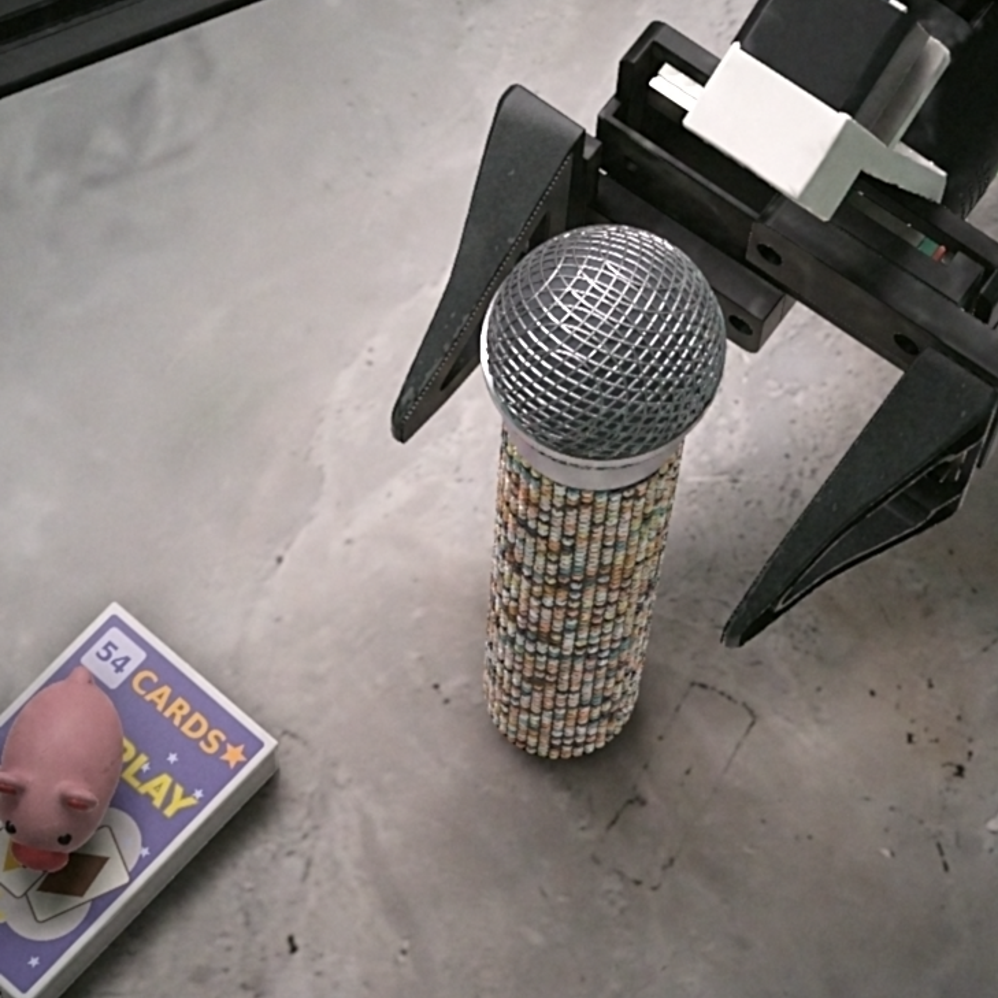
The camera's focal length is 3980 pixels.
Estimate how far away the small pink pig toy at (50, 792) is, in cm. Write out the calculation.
Physical size ≈ 4.8 cm
Edges: (26, 867), (91, 673)
Size in the image = √((91 − 26)² + (867 − 673)²) = 205 px
Distance = focal length × physical size ÷ size in the image = 3980 × 4.8 ÷ 205 = 93.2 cm
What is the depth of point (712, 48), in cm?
106.0
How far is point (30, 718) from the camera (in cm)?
93.6
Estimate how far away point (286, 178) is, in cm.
103.8
